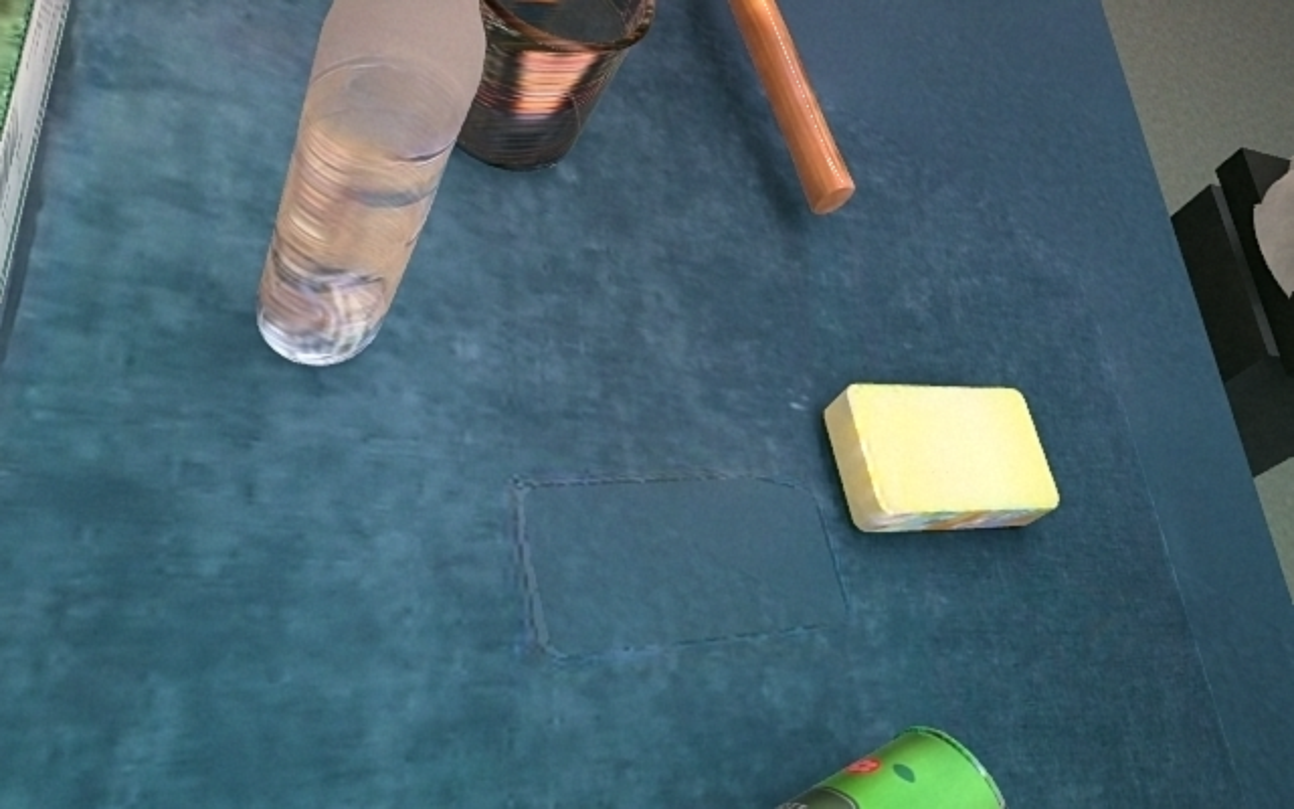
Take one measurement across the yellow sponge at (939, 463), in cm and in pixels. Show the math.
True span ≈ 7.4 cm
Edges: (936, 386), (943, 531)
Apparent span = sqrt((943 - 936)^2 + (531 - 386)^2) = 145 px
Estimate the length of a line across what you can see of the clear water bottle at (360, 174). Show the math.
True span ≈ 5.3 cm
Edges: (291, 157), (436, 193)
Apparent span = sqrt((436 - 291)^2 + (193 - 157)^2) = 149 px
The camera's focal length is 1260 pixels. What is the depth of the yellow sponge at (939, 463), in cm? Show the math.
Distance from the camera = focal length * true span / apparent span = 1260 * 7.4 / 145 = 64.3 cm
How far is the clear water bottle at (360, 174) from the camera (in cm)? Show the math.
Distance from the camera = focal length * true span / apparent span = 1260 * 5.3 / 149 = 44.8 cm
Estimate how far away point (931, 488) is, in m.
0.616
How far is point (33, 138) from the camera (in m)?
0.535
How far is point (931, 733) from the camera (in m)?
0.518
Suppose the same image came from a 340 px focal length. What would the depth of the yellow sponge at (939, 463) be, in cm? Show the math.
Distance from the camera = focal length * true span / apparent span = 340 * 7.4 / 145 = 17.4 cm
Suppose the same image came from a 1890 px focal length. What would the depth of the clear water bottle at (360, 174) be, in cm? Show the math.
Distance from the camera = focal length * true span / apparent span = 1890 * 5.3 / 149 = 67.2 cm
